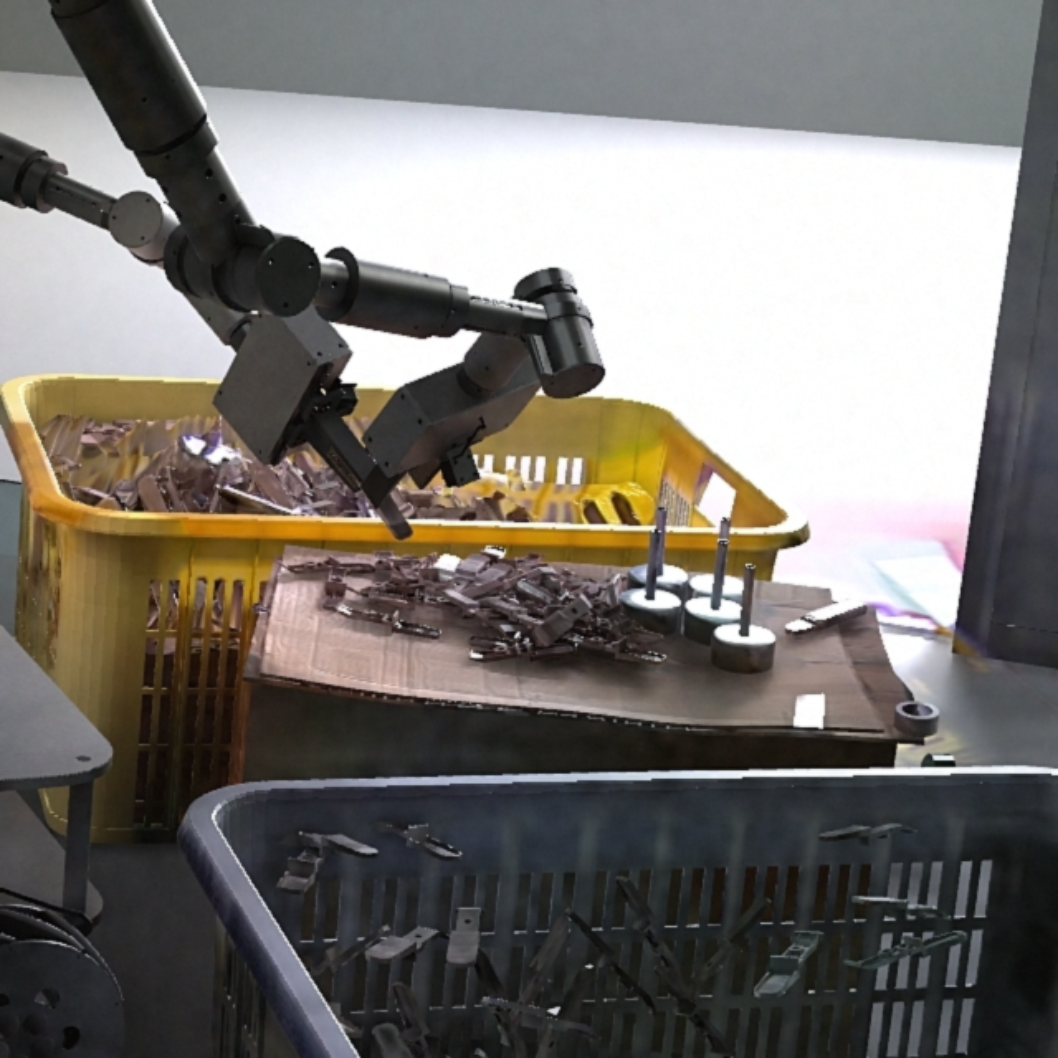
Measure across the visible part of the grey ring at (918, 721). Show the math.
Actual size ≈ 3.9 cm
Edge pixels: (894, 719), (938, 719)
Size in pixels = 938 - 894 = 44 px
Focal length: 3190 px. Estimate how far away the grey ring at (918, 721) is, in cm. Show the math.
Distance = focal length × actual size / size in pixels = 3190 × 3.9 / 44 = 282.8 cm
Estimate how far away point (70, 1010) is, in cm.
255.3
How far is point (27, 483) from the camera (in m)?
3.253
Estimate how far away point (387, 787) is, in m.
2.469
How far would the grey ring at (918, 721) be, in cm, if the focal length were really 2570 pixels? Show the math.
Distance = focal length × actual size / size in pixels = 2570 × 3.9 / 44 = 227.8 cm
